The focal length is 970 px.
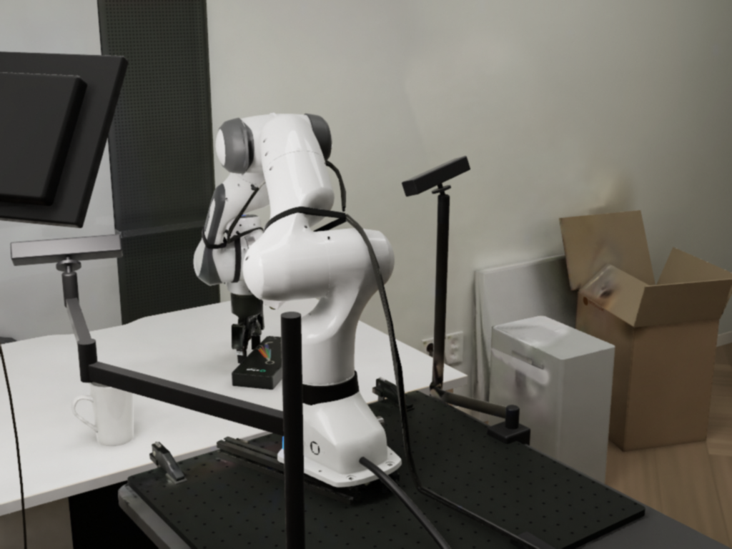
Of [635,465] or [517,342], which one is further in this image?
[635,465]

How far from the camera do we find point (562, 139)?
12.026 ft

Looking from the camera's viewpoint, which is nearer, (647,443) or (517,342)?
(517,342)

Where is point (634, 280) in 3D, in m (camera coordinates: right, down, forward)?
(0.972, 0.022, 3.510)

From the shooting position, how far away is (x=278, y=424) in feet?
4.05

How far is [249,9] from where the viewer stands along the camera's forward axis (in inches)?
113.18

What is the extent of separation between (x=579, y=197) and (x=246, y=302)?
1943mm

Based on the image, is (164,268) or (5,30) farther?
(164,268)

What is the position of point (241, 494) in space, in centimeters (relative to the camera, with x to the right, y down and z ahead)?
(-20.8, 36.8, 162.4)

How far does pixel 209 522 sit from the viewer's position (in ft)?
5.04

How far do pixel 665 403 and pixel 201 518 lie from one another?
7.596ft

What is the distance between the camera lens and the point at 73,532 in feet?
8.72

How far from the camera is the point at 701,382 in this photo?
3.46 metres

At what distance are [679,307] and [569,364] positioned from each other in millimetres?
609

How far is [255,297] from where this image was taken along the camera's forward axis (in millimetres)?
2235

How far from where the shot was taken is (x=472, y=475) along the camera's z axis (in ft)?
5.53

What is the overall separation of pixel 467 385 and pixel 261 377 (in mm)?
1686
